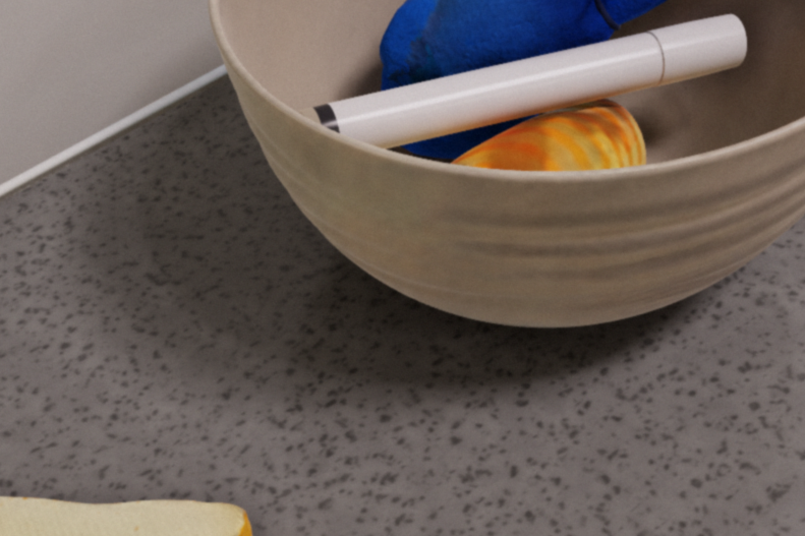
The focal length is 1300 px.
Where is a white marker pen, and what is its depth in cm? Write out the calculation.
Location: (626, 62)
Opposite edges: (519, 60), (531, 114)
Size in the image = √((531 − 519)² + (114 − 60)²) = 55 px
Actual size ≈ 1.6 cm
Depth = focal length × actual size / size in the image = 1300 × 1.6 / 55 = 37.8 cm
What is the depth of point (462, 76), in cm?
38.1
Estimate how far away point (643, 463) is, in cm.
35.6
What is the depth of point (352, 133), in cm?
37.3
